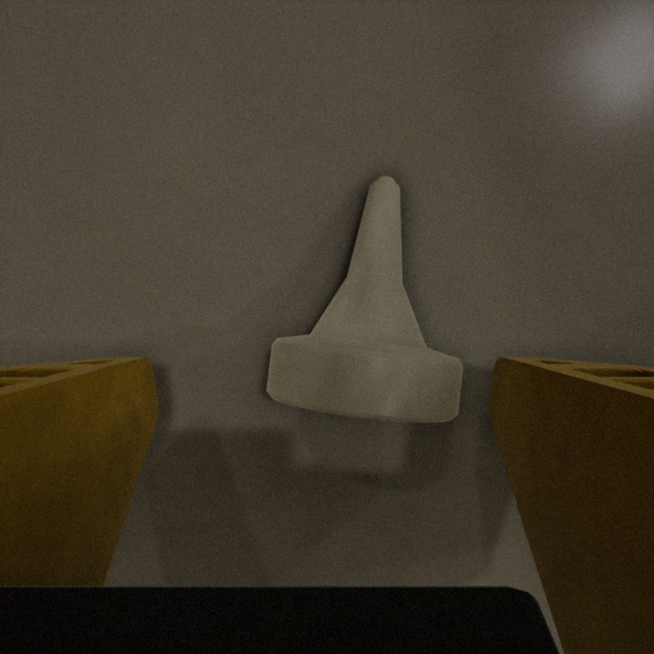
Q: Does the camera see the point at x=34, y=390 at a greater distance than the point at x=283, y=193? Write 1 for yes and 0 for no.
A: 0
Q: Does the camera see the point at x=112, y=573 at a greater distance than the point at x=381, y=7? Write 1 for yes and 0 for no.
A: 1
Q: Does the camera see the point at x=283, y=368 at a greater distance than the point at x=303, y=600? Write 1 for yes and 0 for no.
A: 1
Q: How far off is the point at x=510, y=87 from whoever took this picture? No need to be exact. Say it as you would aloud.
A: Eleven centimetres
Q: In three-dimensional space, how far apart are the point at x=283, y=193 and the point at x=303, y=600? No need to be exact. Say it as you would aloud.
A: Ten centimetres
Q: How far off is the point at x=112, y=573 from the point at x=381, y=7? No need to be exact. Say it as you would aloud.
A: Seventeen centimetres
